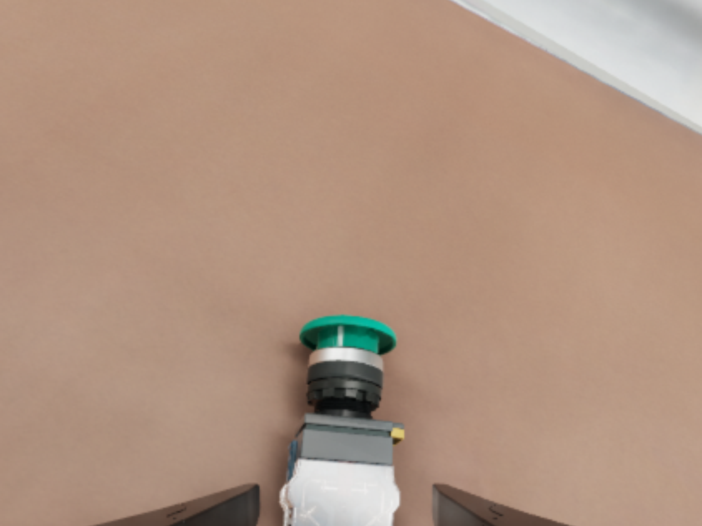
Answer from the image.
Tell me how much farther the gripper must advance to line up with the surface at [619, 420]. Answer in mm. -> Looks like 76 mm.
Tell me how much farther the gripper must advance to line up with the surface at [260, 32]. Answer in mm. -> Looks like 175 mm.
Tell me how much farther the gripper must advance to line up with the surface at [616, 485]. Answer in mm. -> Looks like 56 mm.
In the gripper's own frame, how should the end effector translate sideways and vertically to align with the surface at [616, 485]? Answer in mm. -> To center the surface at [616, 485] on the tool axis, the gripper moves 117 mm right and 27 mm down.
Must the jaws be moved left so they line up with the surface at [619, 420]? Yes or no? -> No.
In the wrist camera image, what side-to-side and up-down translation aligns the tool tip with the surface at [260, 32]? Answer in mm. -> The move is 60 mm left and 206 mm up.
